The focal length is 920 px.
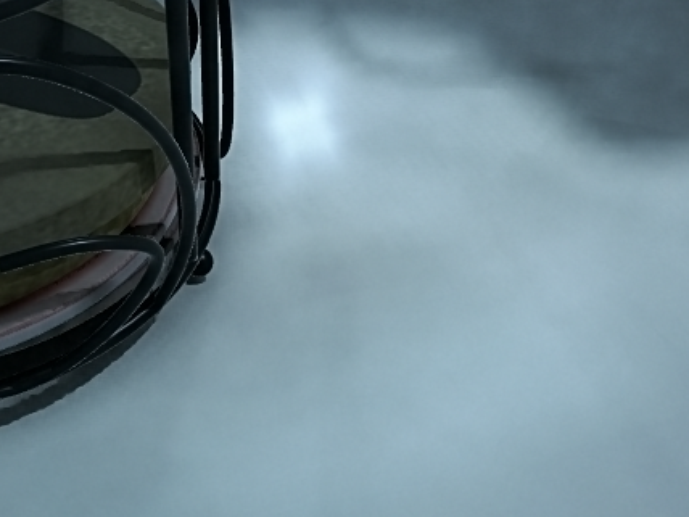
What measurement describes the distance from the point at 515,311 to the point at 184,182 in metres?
0.083

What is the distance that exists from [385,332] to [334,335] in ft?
0.035

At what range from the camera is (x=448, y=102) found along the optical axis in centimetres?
24.6

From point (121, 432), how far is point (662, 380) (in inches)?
4.16

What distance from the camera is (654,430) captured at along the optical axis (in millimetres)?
178

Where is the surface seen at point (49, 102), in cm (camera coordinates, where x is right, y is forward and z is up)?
(-5.4, 16.6, 2.8)

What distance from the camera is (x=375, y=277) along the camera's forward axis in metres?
0.199

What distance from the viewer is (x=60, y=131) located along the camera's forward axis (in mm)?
161

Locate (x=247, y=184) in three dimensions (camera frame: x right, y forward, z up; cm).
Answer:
(-2.3, 21.5, 1.7)

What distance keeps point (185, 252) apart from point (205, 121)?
3.7cm

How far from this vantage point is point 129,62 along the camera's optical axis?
0.177 m

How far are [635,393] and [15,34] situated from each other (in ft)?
0.464

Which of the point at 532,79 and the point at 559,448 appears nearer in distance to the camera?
the point at 559,448

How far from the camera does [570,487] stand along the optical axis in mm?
168

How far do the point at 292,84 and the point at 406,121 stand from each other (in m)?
0.033

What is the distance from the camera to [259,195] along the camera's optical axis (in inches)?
8.38

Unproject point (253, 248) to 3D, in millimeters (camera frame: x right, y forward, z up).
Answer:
(-20, 201, 2)

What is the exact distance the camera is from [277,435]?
0.170 m

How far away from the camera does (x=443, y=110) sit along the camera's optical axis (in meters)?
0.243
